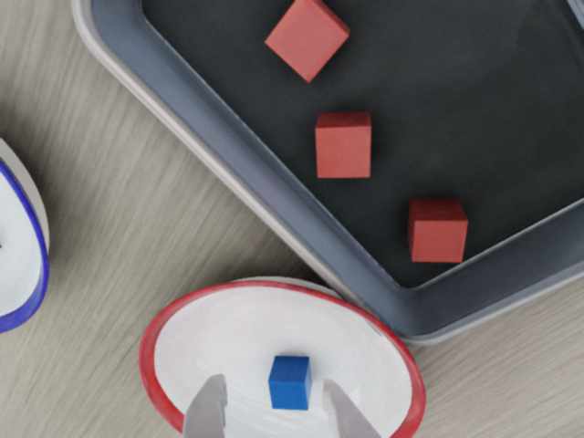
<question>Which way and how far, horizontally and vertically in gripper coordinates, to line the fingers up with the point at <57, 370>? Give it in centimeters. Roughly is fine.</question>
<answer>You'd move 15 centimetres left and 6 centimetres down.</answer>
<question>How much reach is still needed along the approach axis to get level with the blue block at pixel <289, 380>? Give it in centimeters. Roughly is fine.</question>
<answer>4 centimetres.</answer>
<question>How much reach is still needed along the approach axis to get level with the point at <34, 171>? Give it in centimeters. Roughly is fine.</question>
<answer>5 centimetres.</answer>
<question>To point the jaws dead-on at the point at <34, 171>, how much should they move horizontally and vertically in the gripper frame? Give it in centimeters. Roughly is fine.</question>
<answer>Go 12 centimetres left and 8 centimetres up.</answer>
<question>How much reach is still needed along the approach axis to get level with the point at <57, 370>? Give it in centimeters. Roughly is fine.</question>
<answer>10 centimetres.</answer>
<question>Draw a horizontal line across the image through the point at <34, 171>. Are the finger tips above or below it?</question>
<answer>In the image, the finger tips are below the point at <34, 171>.</answer>
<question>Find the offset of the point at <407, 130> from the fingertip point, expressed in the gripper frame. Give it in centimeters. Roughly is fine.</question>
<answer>5 centimetres right, 10 centimetres up, 1 centimetre forward.</answer>
